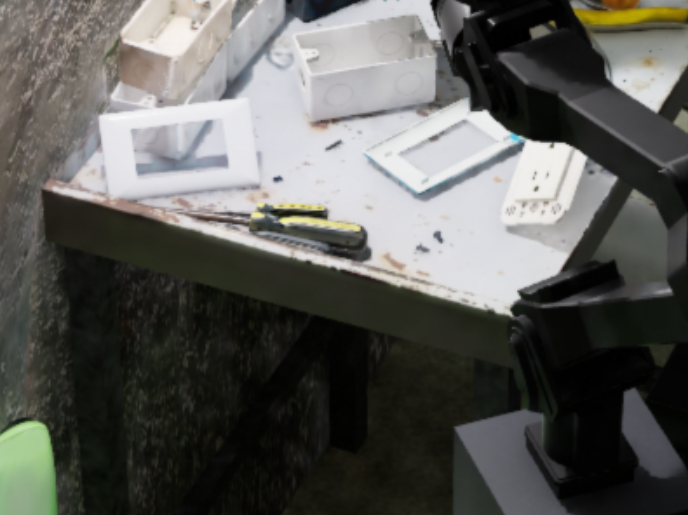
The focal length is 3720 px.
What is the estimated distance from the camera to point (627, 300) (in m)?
2.474

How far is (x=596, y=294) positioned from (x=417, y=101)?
48.7cm

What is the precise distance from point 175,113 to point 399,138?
0.183 meters

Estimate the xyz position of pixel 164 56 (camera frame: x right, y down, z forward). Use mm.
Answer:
(-140, -157, 2900)

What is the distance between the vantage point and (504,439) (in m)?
2.687

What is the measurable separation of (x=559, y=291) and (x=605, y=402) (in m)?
0.098

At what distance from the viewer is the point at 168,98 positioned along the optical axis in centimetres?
293.0

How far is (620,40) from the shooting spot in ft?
10.048

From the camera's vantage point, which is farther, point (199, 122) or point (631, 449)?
point (199, 122)

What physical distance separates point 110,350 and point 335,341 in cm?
59.2

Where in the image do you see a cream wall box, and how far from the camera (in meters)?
(169, 60), 2.900 meters

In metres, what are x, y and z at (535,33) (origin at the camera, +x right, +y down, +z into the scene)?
(0.159, -0.185, 3.075)

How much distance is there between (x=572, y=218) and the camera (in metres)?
2.880

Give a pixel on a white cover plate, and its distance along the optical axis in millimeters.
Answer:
[110, 126], 2901 millimeters

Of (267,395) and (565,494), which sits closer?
(565,494)

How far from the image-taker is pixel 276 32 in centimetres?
307.7

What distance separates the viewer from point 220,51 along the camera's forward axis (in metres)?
2.974

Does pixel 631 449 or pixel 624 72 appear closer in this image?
pixel 631 449

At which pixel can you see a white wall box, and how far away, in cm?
[377, 53], 302.6 cm

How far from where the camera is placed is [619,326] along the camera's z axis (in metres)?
2.497
